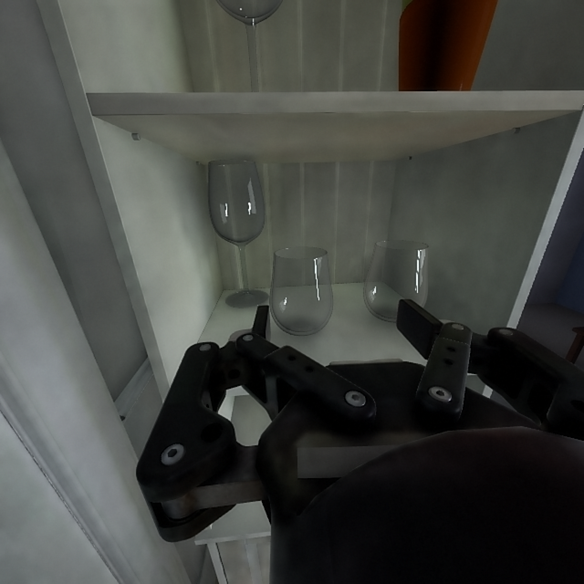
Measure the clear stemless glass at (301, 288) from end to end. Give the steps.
Physical size ≈ 12.7 cm
Edge pixels: (301, 246), (301, 335)
Size in the image = 335 - 246 = 89 px
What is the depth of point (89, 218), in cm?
40.5
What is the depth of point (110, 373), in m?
0.429
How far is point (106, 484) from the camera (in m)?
0.373
